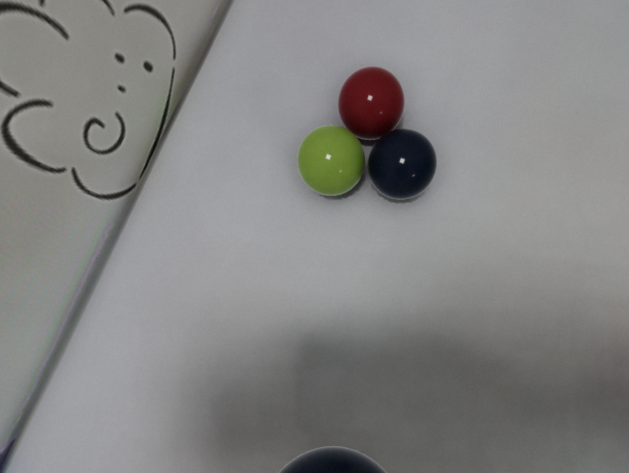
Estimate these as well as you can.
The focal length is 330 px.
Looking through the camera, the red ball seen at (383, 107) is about 0.16 meters away.
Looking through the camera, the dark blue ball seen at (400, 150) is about 0.15 meters away.
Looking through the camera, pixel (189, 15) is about 0.20 meters away.
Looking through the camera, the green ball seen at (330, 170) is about 0.16 meters away.
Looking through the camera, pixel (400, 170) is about 0.15 meters away.
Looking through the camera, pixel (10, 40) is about 0.13 meters away.
